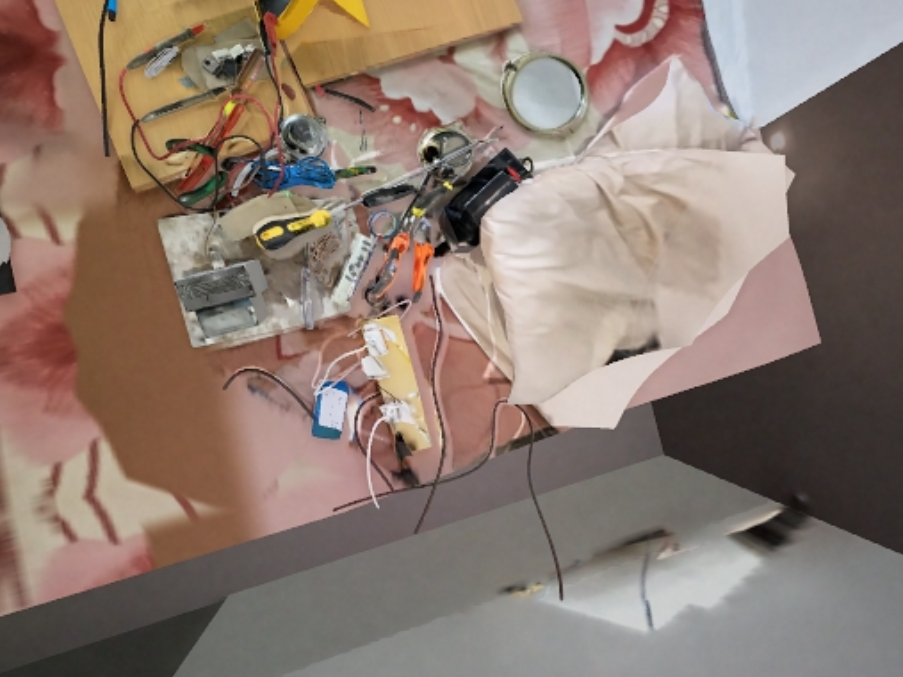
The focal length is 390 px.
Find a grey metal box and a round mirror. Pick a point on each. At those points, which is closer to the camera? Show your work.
Grey metal box: at (223, 319), depth: about 58.4 cm
Round mirror: at (538, 107), depth: about 76.1 cm
Depths: 58.4 < 76.1
Answer: grey metal box
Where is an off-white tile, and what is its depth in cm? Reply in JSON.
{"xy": [189, 239], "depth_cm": 65.0}
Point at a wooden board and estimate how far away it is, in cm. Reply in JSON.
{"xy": [154, 15], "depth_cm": 66.2}
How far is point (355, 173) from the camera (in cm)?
70.2
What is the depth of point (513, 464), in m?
1.322
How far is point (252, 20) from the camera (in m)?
0.687
